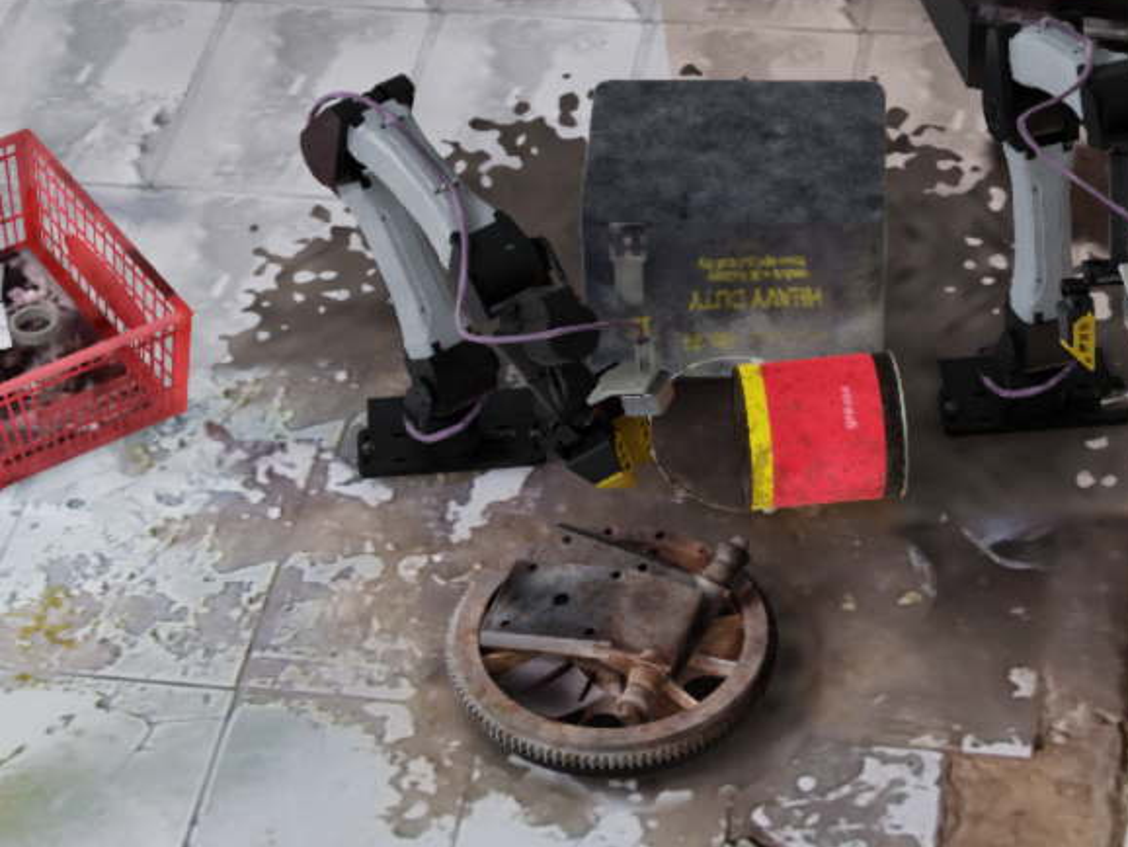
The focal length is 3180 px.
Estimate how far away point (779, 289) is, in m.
3.360
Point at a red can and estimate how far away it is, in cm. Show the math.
Pixel: (838, 442)
Edge pixels: (776, 361), (782, 507)
Span in pixels = √((782 − 776)² + (507 − 361)²) = 146 px
Actual span ≈ 14.8 cm
Distance = focal length × actual span ÷ span in pixels = 3180 × 14.8 ÷ 146 = 322.4 cm
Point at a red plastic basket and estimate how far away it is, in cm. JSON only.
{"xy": [129, 309], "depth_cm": 347.9}
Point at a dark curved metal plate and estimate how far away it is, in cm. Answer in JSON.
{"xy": [557, 693], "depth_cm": 305.4}
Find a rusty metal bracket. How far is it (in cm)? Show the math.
Pixel: (641, 602)
Edge pixels: (497, 595), (686, 636)
Span in pixels = √((686 − 497)² + (636 − 595)²) = 193 px
Actual span ≈ 19.9 cm
Distance = focal length × actual span ÷ span in pixels = 3180 × 19.9 ÷ 193 = 327.9 cm
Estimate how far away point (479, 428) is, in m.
3.350
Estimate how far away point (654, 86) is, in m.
3.488
